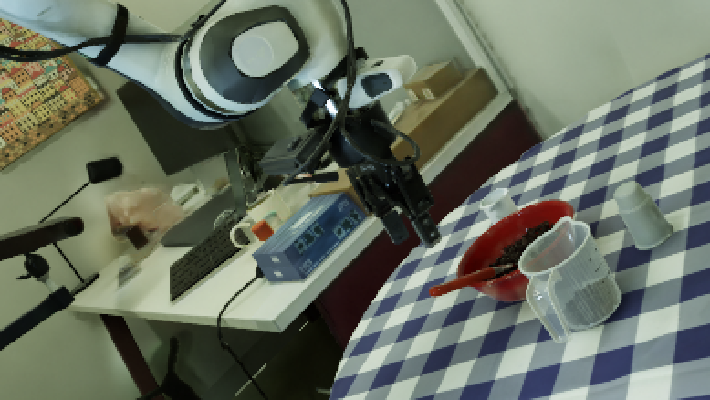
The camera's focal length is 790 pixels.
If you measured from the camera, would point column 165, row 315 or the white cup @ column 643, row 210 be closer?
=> That's the white cup @ column 643, row 210.
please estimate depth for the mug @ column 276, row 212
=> Estimated at 2.0 m.
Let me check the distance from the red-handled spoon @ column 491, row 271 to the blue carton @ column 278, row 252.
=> The distance is about 0.7 m.
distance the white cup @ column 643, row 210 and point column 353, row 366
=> Looks like 0.4 m.
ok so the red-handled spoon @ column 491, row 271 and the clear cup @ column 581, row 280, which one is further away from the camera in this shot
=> the red-handled spoon
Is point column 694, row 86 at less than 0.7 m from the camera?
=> nope
